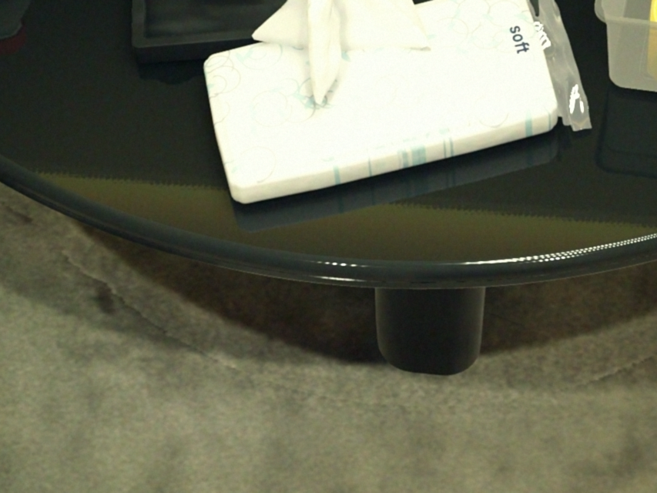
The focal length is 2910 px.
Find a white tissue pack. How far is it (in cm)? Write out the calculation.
Position in the image: (488, 63)
Edges: (211, 115), (567, 35)
Size in pixels = √((567 - 211)² + (115 - 35)²) = 365 px
Physical size ≈ 22.2 cm
Depth = focal length · physical size / size in pixels = 2910 · 22.2 / 365 = 177.0 cm
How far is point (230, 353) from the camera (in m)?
2.156
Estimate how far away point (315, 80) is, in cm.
169.4
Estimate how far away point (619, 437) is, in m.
2.094
